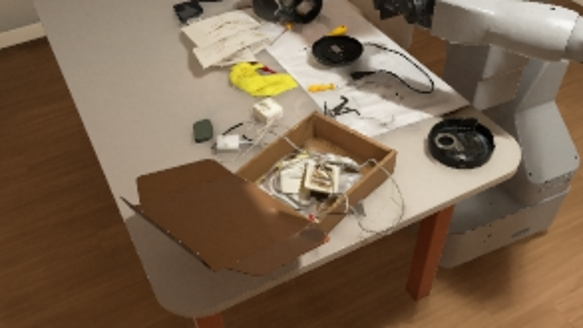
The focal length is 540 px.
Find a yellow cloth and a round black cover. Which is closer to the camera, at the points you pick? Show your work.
Yellow cloth: pixel (255, 82), depth ≈ 144.0 cm
Round black cover: pixel (488, 134), depth ≈ 126.6 cm
Comparison: 126.6 < 144.0
Closer: round black cover
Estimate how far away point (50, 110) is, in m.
2.639
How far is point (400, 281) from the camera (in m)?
1.892
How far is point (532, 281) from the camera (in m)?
1.866
